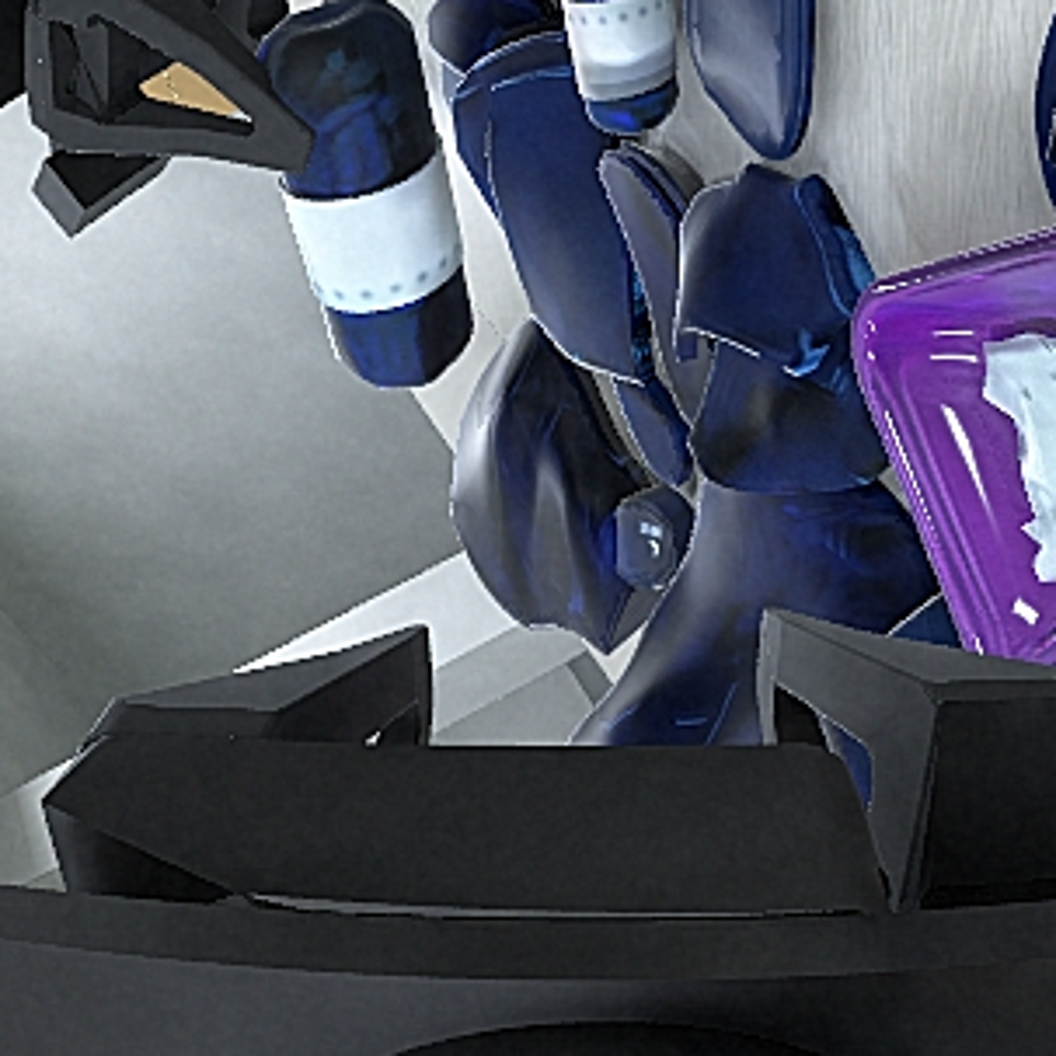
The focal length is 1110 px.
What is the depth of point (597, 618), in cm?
92.9
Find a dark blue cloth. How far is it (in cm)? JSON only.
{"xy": [764, 301], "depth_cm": 43.0}
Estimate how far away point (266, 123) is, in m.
0.232
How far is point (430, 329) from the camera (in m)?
0.278
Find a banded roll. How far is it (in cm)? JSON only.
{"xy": [381, 311], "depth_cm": 26.9}
